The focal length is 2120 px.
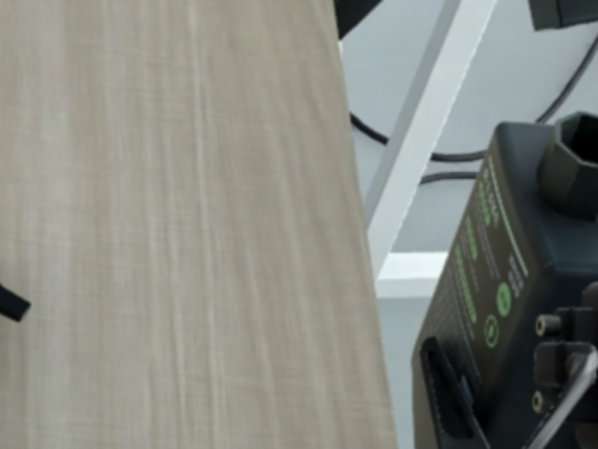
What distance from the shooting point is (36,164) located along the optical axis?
832mm

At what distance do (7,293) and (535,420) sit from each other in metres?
0.224

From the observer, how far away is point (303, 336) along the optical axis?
2.651ft

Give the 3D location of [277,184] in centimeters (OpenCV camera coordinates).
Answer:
(-0.9, -1.6, 85.6)

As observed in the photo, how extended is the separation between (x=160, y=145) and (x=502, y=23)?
4.187ft

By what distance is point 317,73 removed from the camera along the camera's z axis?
903mm

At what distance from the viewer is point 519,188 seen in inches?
22.80

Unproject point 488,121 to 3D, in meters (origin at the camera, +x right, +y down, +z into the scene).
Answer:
(0.179, -0.097, 1.998)

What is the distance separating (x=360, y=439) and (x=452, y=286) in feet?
0.561

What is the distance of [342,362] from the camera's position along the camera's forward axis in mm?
805

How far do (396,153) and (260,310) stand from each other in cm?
87.7

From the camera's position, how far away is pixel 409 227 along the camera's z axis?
1.885 metres

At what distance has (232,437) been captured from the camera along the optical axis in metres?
0.769

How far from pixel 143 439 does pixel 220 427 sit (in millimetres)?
30

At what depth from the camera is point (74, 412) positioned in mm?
760

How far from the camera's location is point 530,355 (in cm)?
57.9

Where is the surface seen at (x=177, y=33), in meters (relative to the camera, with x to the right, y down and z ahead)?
(-0.052, -0.081, 0.899)
